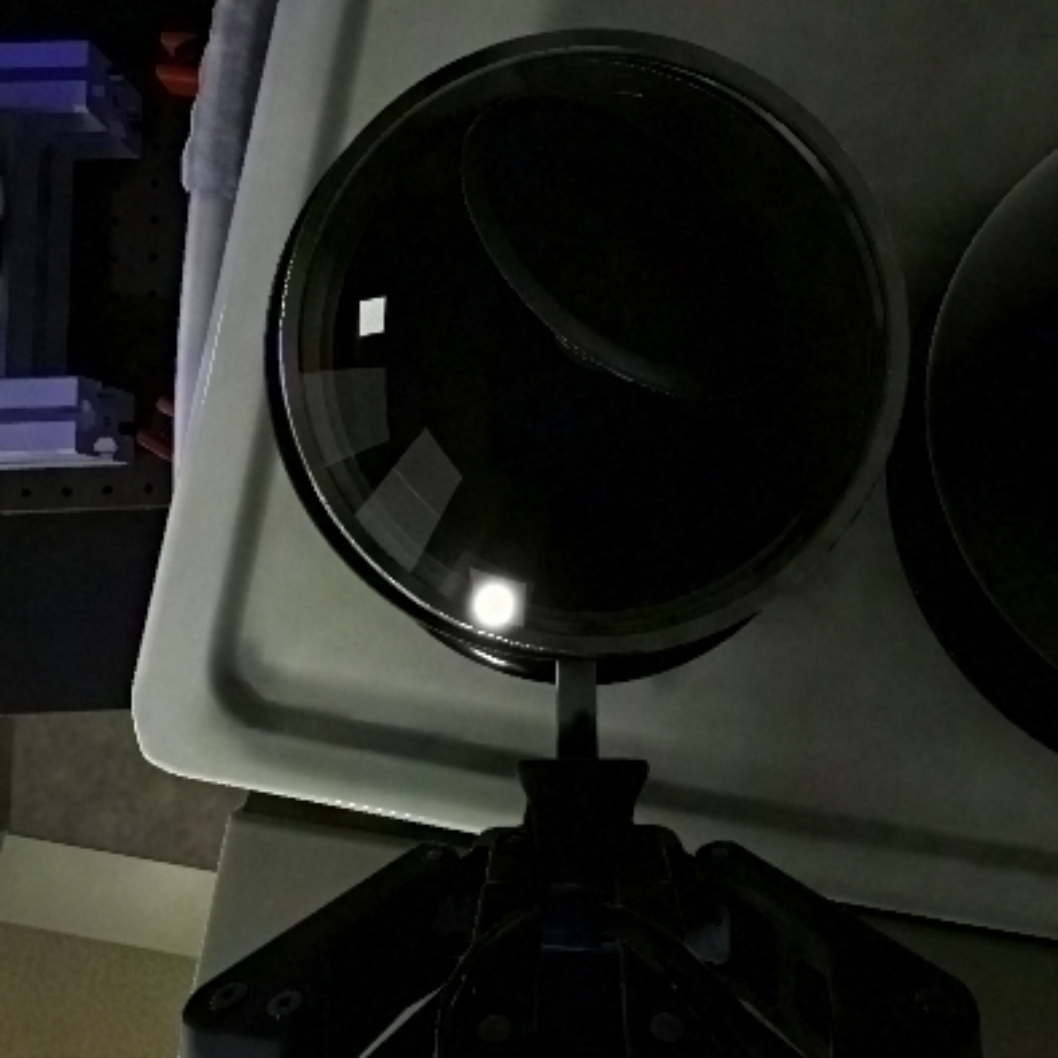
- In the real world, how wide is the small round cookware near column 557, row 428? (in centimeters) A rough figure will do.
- Approximately 15 cm.
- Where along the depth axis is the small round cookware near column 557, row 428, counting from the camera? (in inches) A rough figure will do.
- 5 in from the camera.
